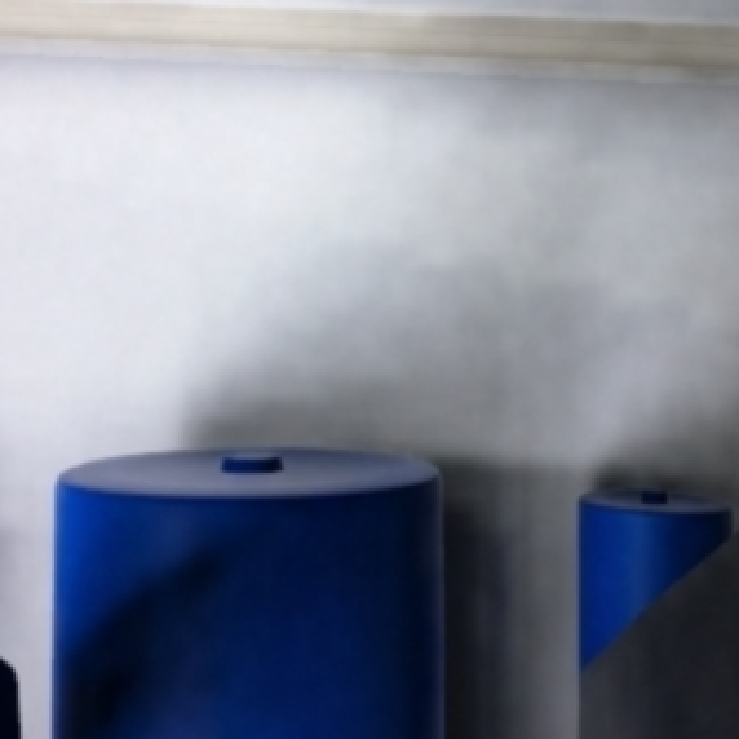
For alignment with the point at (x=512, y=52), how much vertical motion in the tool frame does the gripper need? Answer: Just 5.0 cm up.
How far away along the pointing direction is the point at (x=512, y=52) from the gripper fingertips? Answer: The point at (x=512, y=52) is 3.8 cm ahead.
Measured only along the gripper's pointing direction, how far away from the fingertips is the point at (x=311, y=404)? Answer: About 3.3 cm.
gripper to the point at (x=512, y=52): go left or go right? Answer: Hmm, right.
